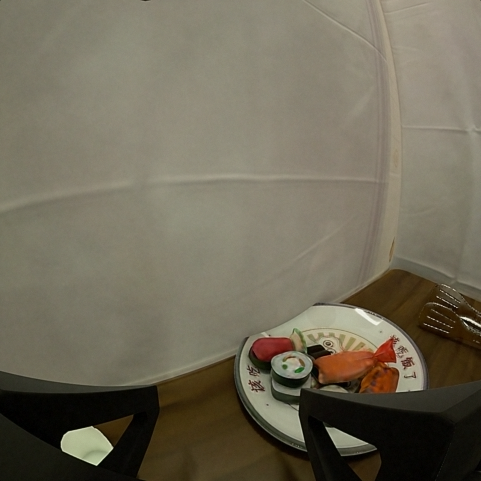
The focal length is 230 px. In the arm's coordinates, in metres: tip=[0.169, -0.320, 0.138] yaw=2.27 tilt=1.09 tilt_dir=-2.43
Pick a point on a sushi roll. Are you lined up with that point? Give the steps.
Sushi roll: at (299, 366)
Spot straight below the gripper: (236, 464)
Error right in the image: about 0.052 m
Error up in the image: about 0.069 m
Image right, in the arm's axes = (cos(yaw), sin(yaw)) = (cos(2.27), sin(2.27)) = (-0.644, 0.765)
Image up, in the arm's axes = (-sin(yaw), cos(yaw)) = (-0.765, -0.644)
Move = error right * image right + error up * image up = 0.052 * (-0.644, 0.765) + 0.069 * (-0.765, -0.644) = (-0.086, -0.005) m
Target = tip + move = (0.169, -0.320) + (-0.086, -0.005) = (0.083, -0.325) m
Distance to move = sqrt((-0.086)^2 + (-0.005)^2) = 0.086 m
Lined up (within 0.02 m)? 0.086 >= 0.02, so no
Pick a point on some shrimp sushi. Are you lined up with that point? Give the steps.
Shrimp sushi: at (340, 373)
Spot straight below the gripper: (236, 464)
Error right in the image: about 0.086 m
Error up in the image: about 0.060 m
Image right, in the arm's axes = (cos(yaw), sin(yaw)) = (cos(2.27), sin(2.27)) = (-0.644, 0.765)
Image up, in the arm's axes = (-sin(yaw), cos(yaw)) = (-0.765, -0.644)
Move = error right * image right + error up * image up = 0.086 * (-0.644, 0.765) + 0.060 * (-0.765, -0.644) = (-0.101, 0.027) m
Target = tip + move = (0.169, -0.320) + (-0.101, 0.027) = (0.068, -0.293) m
Distance to move = sqrt((-0.101)^2 + 0.027^2) = 0.105 m
Lined up (within 0.02 m)? 0.105 >= 0.02, so no
